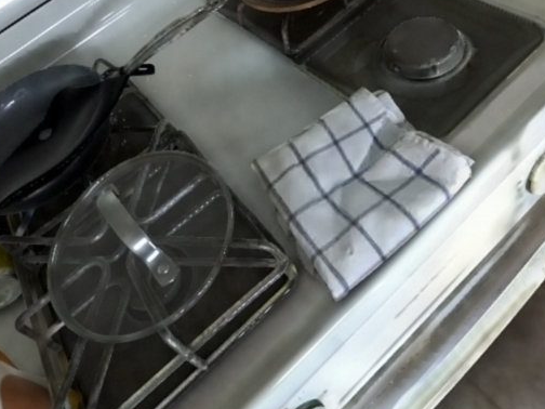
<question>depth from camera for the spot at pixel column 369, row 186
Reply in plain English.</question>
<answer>In camera coordinates, the spot at pixel column 369, row 186 has a depth of 39.4 cm.</answer>
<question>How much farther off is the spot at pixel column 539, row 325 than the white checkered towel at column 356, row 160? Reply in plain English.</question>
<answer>Along the optical axis, the spot at pixel column 539, row 325 is offset behind the white checkered towel at column 356, row 160 by 73.8 cm.</answer>
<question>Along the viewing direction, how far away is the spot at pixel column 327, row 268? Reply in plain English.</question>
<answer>The camera is separated from the spot at pixel column 327, row 268 by 35.9 cm.</answer>
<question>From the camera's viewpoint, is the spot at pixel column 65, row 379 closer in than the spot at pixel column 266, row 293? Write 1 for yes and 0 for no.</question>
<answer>1</answer>
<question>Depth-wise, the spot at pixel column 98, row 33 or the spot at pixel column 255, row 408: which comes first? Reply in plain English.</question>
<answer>In this photo, of the spot at pixel column 98, row 33 and the spot at pixel column 255, row 408, the one closer to the camera is the spot at pixel column 255, row 408.</answer>
